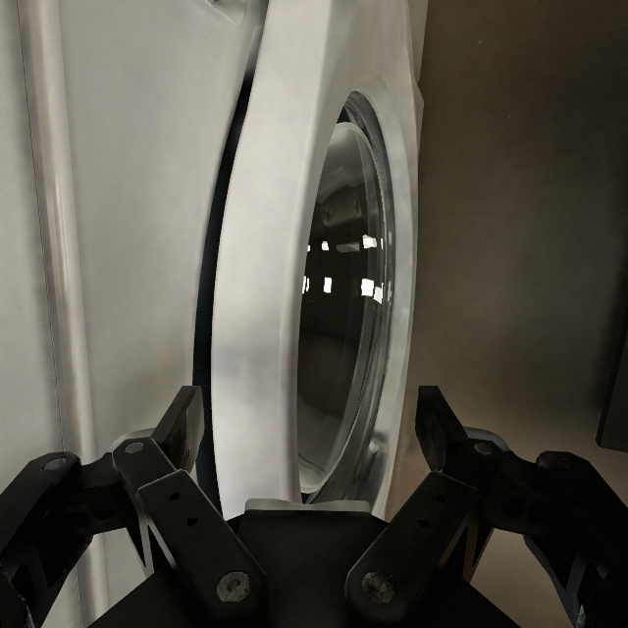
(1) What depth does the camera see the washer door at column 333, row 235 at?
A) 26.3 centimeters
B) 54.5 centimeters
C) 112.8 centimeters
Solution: B)
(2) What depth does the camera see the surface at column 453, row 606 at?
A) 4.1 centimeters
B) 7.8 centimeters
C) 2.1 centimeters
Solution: B)
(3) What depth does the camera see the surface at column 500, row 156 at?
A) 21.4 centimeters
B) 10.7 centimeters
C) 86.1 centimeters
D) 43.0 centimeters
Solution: C)
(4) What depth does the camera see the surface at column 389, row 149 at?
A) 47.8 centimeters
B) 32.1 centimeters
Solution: A)
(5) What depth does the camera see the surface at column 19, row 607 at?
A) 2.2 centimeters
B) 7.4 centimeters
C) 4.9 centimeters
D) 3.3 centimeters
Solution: B)
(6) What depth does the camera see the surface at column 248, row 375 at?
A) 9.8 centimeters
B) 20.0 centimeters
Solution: B)
